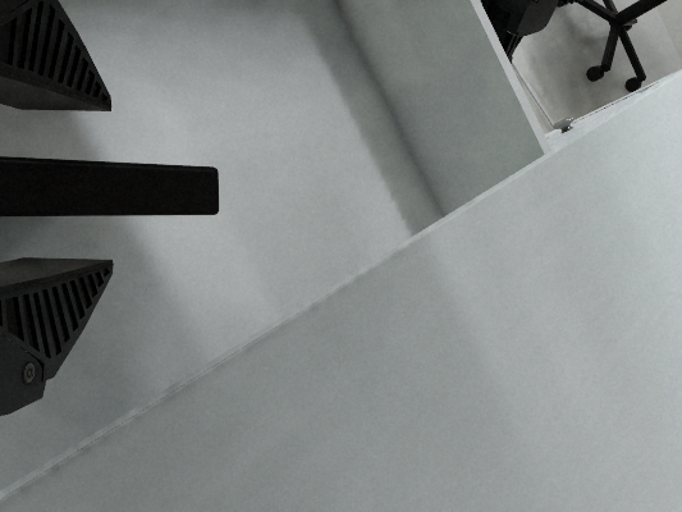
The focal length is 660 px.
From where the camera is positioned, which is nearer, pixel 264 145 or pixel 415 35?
pixel 264 145

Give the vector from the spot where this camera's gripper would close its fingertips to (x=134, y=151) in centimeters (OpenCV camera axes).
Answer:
(-3.5, -3.8, 17.7)

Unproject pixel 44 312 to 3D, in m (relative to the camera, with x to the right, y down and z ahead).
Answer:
(-0.072, 0.014, 0.163)

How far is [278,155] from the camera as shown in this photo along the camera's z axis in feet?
1.460

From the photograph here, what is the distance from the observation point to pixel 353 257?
0.462 metres

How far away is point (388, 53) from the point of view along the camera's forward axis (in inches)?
20.13

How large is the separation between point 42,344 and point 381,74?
0.409m

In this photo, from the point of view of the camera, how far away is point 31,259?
20.0 cm

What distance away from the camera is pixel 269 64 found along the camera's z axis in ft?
1.518

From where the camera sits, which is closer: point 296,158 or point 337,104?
point 296,158

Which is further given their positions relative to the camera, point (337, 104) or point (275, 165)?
point (337, 104)

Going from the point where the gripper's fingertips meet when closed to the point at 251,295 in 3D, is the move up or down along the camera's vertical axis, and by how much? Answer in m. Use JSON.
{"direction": "down", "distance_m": 0.045}

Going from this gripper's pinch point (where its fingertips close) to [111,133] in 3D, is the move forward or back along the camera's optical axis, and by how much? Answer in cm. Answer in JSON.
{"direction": "forward", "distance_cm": 17.1}

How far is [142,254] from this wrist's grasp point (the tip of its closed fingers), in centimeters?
16.6

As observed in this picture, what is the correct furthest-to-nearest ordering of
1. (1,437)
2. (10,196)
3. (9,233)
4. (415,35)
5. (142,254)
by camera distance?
(415,35)
(142,254)
(9,233)
(1,437)
(10,196)

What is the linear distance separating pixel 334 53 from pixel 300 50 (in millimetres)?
34

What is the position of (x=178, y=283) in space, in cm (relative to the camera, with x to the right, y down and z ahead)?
(-9.0, 1.5, 37.4)

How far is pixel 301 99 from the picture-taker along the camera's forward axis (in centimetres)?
47.3

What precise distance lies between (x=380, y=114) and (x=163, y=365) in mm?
269

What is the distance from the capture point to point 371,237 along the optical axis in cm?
47.9

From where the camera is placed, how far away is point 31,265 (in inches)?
7.30

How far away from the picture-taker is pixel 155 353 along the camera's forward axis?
1.162 feet

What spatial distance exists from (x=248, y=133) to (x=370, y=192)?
10.4 centimetres

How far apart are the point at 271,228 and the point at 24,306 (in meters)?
0.271

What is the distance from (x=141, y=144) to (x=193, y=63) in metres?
0.073

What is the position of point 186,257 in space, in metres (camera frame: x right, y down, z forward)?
(-0.088, 0.001, 0.381)

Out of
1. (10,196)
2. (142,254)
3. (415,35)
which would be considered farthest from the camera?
(415,35)
